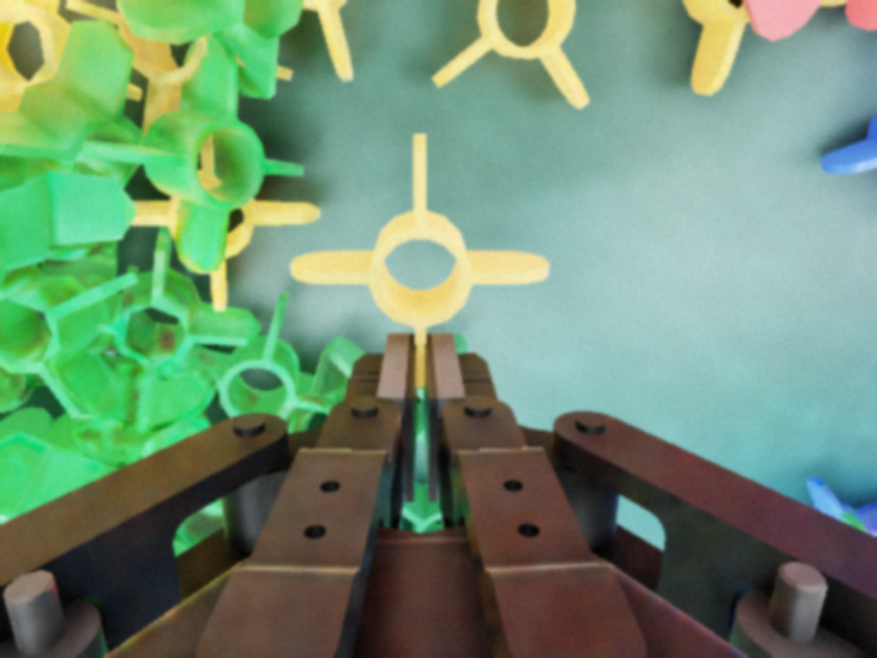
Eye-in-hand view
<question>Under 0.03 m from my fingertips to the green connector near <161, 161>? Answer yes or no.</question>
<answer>No</answer>
